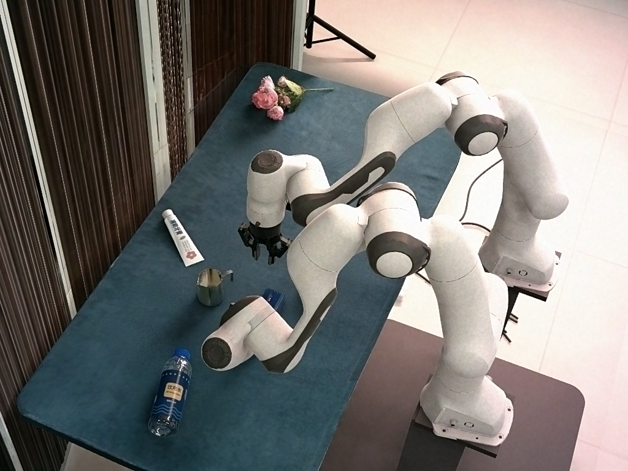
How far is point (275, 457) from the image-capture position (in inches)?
83.33

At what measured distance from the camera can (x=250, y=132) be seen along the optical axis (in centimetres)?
280.2

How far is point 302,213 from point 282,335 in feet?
0.87

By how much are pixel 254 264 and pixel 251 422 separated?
47.3 cm

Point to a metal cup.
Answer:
(211,296)

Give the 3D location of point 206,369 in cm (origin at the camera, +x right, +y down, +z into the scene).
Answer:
(-26.3, 32.8, 225.5)

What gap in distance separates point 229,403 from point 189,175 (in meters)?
0.76

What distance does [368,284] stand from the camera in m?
2.46

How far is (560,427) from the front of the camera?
9.407ft

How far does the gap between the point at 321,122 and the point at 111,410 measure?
3.729 feet

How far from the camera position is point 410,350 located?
3014 mm

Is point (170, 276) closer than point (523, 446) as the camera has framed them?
Yes

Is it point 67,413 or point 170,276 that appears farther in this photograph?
point 170,276

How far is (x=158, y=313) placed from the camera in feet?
7.72

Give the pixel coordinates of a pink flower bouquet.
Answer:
(266,89)

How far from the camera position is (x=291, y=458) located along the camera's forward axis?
2.12 m

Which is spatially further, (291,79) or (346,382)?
(291,79)

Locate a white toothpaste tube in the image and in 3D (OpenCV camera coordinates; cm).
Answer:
(195, 257), at (-31.8, 5.8, 247.2)

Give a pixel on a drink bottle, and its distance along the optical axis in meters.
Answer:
(173, 398), 2.122 meters

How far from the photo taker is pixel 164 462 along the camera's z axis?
2091 millimetres

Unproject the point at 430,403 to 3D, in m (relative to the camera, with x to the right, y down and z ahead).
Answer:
(0.274, 0.395, 2.173)
